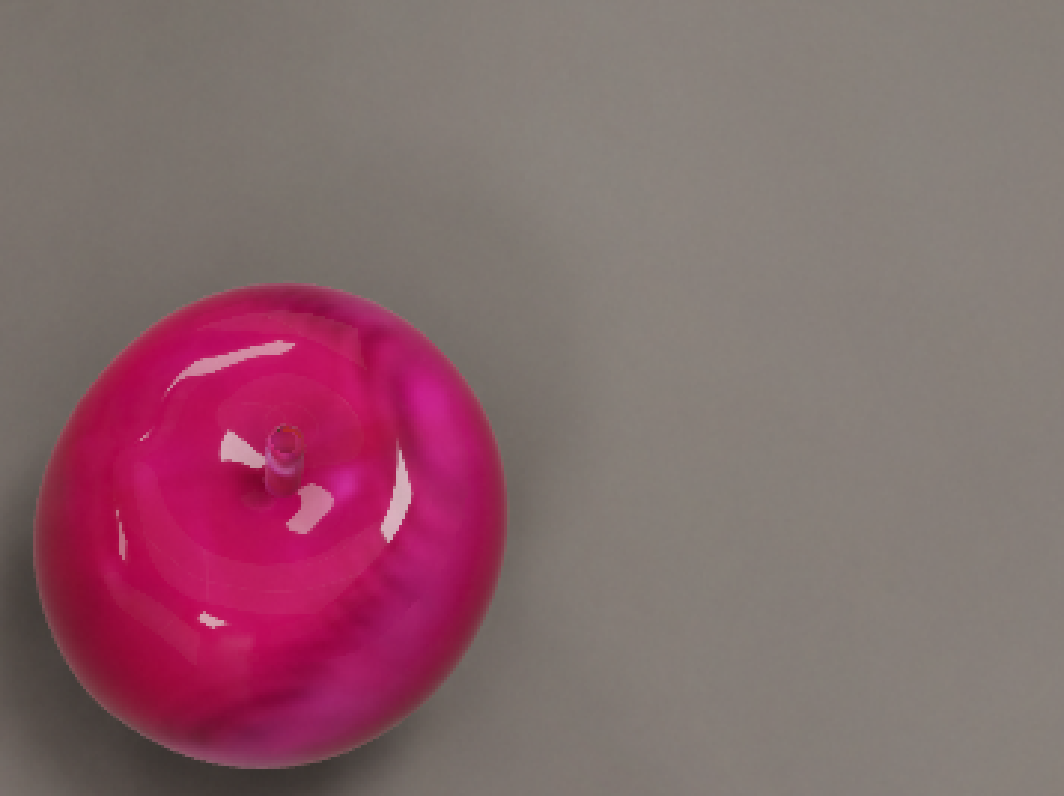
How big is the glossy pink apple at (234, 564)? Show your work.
True span ≈ 8.0 cm
Endpoints: (98, 701), (445, 355)
Apparent span = √((445 - 98)² + (701 - 355)²) = 490 px
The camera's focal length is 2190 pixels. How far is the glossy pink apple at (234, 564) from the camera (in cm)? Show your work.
Distance = focal length · true span / apparent span = 2190 · 8.0 / 490 = 35.8 cm
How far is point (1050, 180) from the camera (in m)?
0.466
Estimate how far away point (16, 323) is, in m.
0.429
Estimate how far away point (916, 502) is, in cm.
43.0
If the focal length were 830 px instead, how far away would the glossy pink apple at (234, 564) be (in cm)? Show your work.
Distance = focal length · true span / apparent span = 830 · 8.0 / 490 = 13.6 cm
